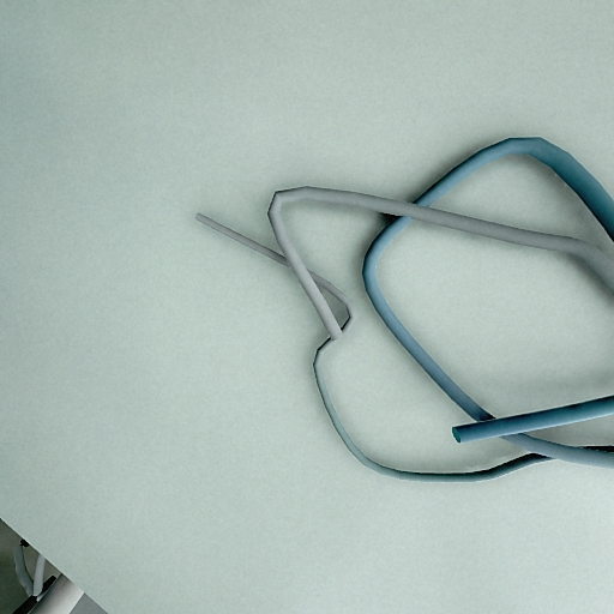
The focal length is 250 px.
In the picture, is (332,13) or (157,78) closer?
(332,13)

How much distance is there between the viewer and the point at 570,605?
0.127 m

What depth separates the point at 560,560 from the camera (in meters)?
0.125

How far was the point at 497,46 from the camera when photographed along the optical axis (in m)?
0.107

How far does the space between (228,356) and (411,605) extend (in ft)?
0.604

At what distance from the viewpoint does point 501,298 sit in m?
0.118

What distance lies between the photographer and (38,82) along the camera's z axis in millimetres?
167

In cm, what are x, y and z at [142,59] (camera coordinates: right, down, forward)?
(-9.8, -14.7, 14.7)

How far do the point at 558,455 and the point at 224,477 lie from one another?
0.183 metres

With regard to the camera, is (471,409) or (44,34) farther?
(44,34)

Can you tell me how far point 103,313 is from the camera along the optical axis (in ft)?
0.583

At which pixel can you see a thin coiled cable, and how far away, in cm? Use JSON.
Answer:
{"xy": [602, 456], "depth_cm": 10.4}

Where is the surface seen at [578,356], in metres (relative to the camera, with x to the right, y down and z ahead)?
(0.124, 0.023, 0.113)

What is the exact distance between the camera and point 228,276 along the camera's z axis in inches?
5.93

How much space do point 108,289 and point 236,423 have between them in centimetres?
12.9

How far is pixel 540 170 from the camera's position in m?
0.109

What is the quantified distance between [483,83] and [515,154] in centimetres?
3.5

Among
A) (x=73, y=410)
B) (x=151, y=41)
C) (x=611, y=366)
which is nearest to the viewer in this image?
(x=611, y=366)
